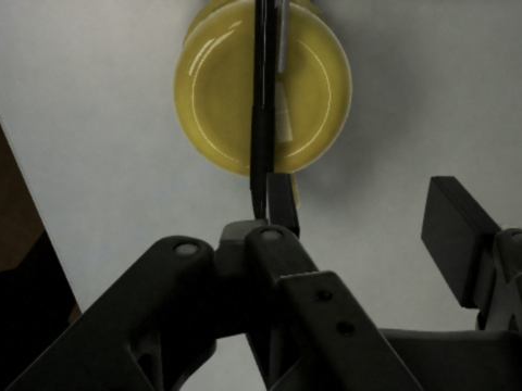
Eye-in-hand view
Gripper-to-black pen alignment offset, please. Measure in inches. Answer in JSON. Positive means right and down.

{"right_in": -1.1, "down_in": -0.2}

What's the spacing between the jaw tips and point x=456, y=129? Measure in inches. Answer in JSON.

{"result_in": 8.6}

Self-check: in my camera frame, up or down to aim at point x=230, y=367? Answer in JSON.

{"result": "down"}

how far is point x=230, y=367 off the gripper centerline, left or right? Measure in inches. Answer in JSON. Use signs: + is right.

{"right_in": -1.9}

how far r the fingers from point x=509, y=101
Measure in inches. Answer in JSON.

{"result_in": 9.1}

